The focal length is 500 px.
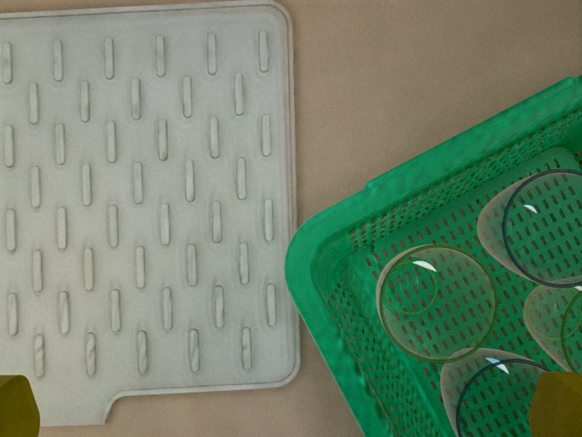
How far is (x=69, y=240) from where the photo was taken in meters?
0.397

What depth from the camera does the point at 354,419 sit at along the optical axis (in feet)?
1.286

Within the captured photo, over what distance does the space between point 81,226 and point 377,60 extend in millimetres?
270

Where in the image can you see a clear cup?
(446, 286)

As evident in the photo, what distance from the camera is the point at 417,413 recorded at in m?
0.387

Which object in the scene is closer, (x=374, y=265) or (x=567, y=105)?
(x=567, y=105)

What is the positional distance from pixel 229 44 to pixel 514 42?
22.5cm

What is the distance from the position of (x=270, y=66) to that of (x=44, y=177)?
20.1 cm

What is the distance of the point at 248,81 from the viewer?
396mm

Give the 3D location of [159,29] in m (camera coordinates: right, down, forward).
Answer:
(-0.105, -0.151, 0.398)

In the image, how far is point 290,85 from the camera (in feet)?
1.288

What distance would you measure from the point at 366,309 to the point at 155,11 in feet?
0.949

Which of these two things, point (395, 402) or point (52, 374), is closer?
point (395, 402)

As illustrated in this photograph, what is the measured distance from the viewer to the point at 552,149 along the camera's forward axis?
0.388 m

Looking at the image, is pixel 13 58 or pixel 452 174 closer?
pixel 452 174

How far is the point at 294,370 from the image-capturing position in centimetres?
38.9

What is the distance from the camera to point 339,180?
1.298ft

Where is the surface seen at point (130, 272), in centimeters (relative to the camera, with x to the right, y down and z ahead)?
(-12.7, 4.3, 39.5)
